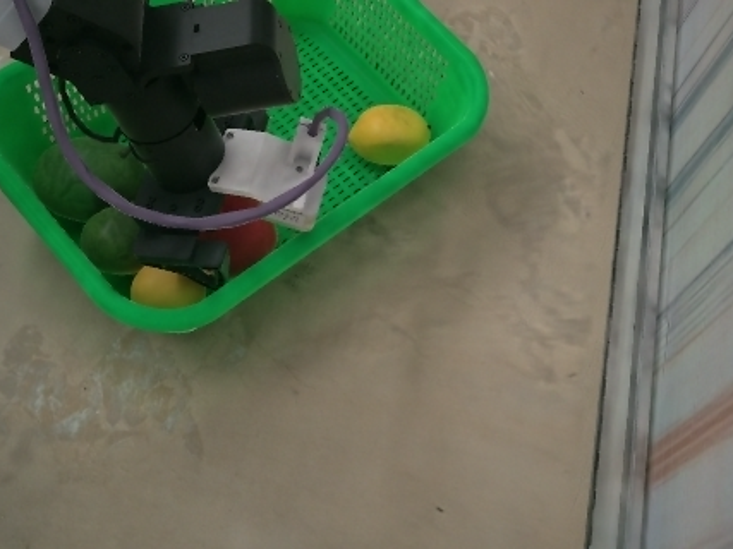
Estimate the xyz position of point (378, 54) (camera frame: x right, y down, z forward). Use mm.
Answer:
(11, -209, 979)

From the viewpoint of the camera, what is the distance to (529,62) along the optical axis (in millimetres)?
1000

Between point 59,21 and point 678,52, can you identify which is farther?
point 678,52

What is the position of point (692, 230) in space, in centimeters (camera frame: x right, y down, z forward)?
(28.1, -3.8, 88.9)

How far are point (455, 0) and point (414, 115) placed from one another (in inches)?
7.56

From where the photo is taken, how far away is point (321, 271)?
86.9 cm

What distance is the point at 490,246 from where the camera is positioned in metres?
0.903

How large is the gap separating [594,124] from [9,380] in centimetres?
56.8

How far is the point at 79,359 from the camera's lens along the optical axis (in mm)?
807

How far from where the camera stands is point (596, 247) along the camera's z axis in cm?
91.7

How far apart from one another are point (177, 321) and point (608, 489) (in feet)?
1.221

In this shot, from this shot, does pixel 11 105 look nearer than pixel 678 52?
Yes

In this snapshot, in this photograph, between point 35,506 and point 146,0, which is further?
point 35,506

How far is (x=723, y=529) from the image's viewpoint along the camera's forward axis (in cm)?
69.1

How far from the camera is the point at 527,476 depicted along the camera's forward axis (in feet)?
2.672

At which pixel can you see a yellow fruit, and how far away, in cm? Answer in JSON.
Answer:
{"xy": [388, 141], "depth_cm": 87.8}

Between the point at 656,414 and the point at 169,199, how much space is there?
441 millimetres

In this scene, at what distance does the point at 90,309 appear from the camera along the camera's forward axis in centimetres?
82.6
